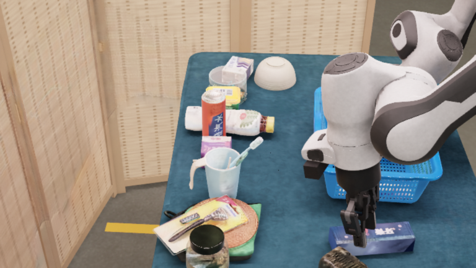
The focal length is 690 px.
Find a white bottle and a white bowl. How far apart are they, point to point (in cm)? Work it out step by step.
White bottle: at (251, 122), depth ≈ 167.4 cm
White bowl: at (267, 75), depth ≈ 187.8 cm
Gap in the image plane ≈ 13.8 cm
Depth gap = 187.8 − 167.4 = 20.4 cm
Total distance = √(gap in the image plane² + depth gap²) = √(13.8² + 20.4²) = 24.6 cm
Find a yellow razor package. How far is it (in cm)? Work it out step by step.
Position in the image: (220, 218)
Edge pixels: (161, 242), (239, 207)
Apparent size = √((239 − 161)² + (242 − 207)²) = 85 px
Real size ≈ 18.1 cm
Depth = focal length × real size ÷ apparent size = 690 × 18.1 ÷ 85 = 146.9 cm
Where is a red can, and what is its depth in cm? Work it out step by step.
Position in the image: (215, 115)
Edge pixels: (213, 89), (213, 136)
Apparent size = 136 − 89 = 47 px
Real size ≈ 11.1 cm
Depth = focal length × real size ÷ apparent size = 690 × 11.1 ÷ 47 = 163.0 cm
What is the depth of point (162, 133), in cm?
260.8
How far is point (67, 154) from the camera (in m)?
2.261
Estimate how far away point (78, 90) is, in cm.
226.8
